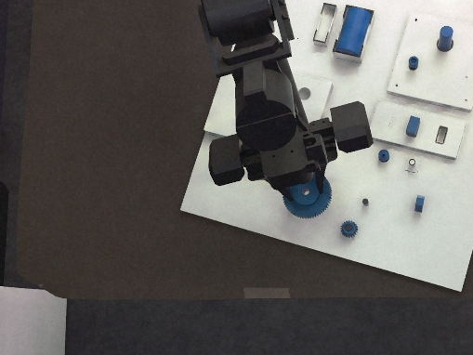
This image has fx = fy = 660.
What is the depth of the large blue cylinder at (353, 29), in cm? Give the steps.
True span: about 5.9 cm
Endpoints: (347, 52), (360, 8)
Apparent span = sqrt((360 - 347)^2 + (52 - 8)^2) = 46 px
Distance from the camera = focal length * true span / apparent span = 660 * 5.9 / 46 = 84.7 cm
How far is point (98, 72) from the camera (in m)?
0.946
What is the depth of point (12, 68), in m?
1.942
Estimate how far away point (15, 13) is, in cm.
196.6
